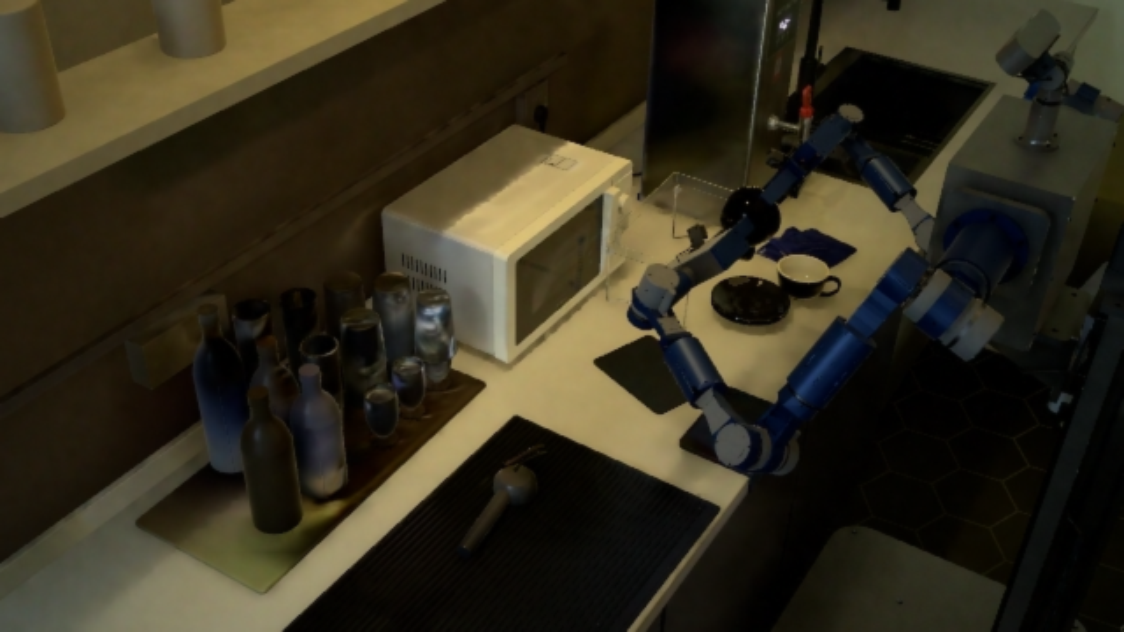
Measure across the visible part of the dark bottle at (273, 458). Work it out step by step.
Actual span ≈ 7.7 cm
Edges: (242, 463), (294, 456)
Span in pixels = √((294 - 242)² + (463 - 456)²) = 52 px
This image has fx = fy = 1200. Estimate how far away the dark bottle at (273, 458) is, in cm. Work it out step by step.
Depth = focal length × actual span / span in pixels = 1200 × 7.7 / 52 = 177.7 cm
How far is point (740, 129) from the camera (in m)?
2.54
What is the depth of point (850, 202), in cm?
281.1
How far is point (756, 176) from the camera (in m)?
2.63
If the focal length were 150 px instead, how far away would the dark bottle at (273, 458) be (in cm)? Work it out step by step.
Depth = focal length × actual span / span in pixels = 150 × 7.7 / 52 = 22.2 cm
